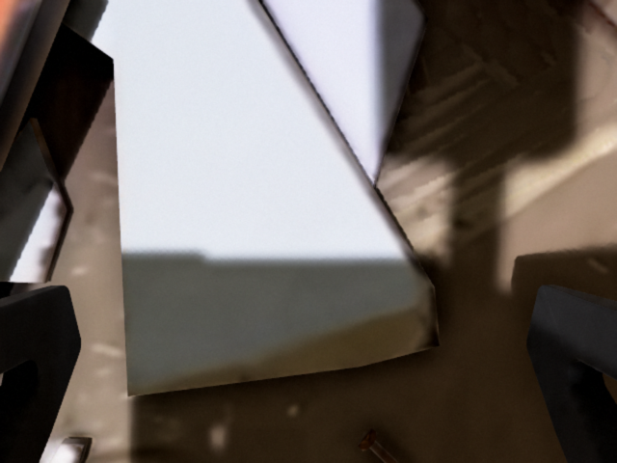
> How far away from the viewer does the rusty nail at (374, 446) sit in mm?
Roughly 126 mm.
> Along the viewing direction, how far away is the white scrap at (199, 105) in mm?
107 mm or so.
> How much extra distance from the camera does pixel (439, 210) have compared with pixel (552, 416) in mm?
It's 36 mm deeper.
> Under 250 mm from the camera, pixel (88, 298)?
Yes
